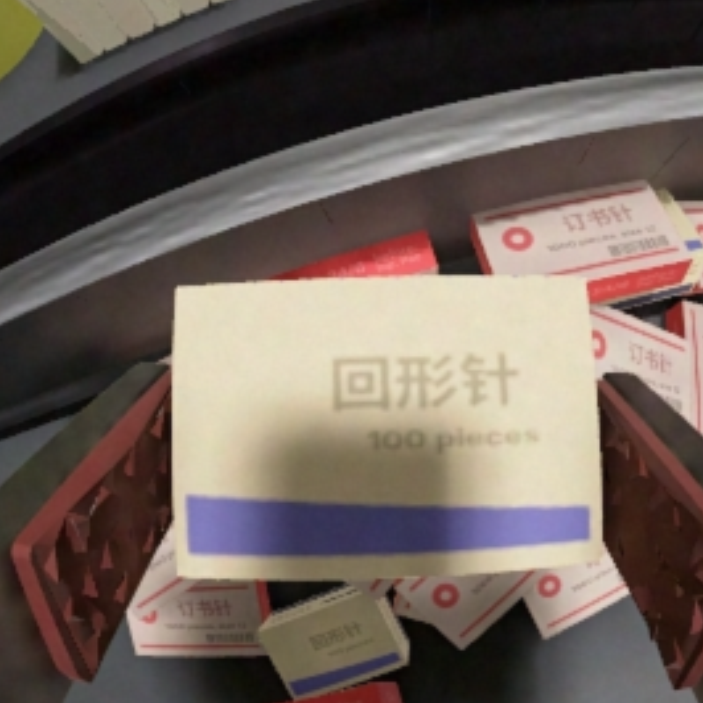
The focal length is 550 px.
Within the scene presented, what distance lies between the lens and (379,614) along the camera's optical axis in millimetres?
201

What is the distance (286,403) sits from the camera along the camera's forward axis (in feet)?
0.211

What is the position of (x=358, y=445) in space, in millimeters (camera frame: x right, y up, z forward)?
(1, -11, 63)

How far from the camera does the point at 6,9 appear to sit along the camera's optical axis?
0.253 m

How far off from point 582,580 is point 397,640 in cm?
8.1

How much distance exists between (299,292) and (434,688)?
22.5 cm

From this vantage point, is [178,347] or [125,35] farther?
[125,35]

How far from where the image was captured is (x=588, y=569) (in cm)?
20.2

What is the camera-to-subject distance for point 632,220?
0.168 meters

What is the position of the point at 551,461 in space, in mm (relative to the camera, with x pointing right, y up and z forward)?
(23, -13, 61)

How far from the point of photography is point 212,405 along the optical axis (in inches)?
2.55

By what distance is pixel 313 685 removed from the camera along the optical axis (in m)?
0.200

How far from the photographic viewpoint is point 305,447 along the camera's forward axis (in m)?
0.063

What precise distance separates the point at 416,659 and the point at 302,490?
0.666 ft

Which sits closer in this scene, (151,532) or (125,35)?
(151,532)

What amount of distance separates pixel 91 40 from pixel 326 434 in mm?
314

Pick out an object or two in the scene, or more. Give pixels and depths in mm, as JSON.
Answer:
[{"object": "red white box", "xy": [566, 231], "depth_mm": 171}, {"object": "cream box", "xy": [268, 413], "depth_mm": 64}]
